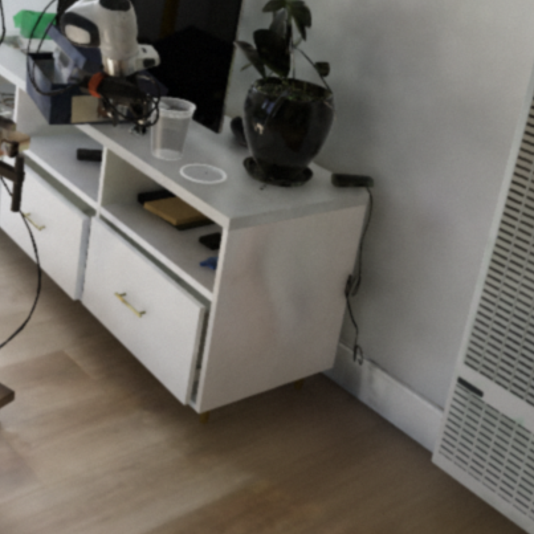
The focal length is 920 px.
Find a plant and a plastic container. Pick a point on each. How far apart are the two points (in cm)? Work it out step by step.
Plant: pixel (292, 106), depth ≈ 219.1 cm
Plastic container: pixel (162, 131), depth ≈ 230.4 cm
Difference across the image ≈ 32.9 cm
Depth difference = 230.4 - 219.1 = 11.3 cm
Straight-line distance = √(difference across the image² + depth difference²) = √(32.9² + 11.3²) = 34.8 cm
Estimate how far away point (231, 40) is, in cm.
242.6
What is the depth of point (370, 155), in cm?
243.7
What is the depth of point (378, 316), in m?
2.472
